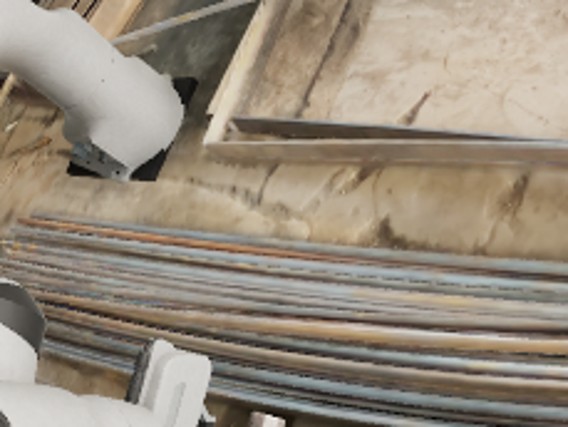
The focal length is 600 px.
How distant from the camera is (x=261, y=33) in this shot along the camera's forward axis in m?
0.796

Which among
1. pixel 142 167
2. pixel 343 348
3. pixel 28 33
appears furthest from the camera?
pixel 142 167

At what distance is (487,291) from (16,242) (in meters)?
0.735

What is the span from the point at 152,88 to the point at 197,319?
1.141 ft

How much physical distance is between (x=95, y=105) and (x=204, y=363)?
0.390 meters

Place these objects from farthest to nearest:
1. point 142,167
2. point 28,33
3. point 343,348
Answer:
point 142,167
point 28,33
point 343,348

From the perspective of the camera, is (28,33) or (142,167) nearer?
(28,33)

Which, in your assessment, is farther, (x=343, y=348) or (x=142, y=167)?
(x=142, y=167)

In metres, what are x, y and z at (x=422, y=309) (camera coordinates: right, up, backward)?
(0.130, -0.090, -0.549)

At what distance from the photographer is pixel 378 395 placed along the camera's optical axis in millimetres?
517

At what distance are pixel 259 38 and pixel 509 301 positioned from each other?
48.7cm

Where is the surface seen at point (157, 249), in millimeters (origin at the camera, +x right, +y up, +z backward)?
(-159, -46, -748)

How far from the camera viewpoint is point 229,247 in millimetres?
695

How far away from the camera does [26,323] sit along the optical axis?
1.442 ft

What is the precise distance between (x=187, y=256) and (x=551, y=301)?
0.422 m

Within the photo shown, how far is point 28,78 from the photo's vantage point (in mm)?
690

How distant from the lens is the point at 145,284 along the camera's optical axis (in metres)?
0.735

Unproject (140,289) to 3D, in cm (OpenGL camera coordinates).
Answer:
(-17.6, -9.3, -71.9)

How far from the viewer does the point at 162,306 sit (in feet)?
2.295

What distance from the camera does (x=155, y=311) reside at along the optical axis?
2.213 ft

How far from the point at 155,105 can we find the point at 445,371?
20.78 inches

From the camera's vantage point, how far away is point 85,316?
737mm

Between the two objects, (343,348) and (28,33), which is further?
(28,33)
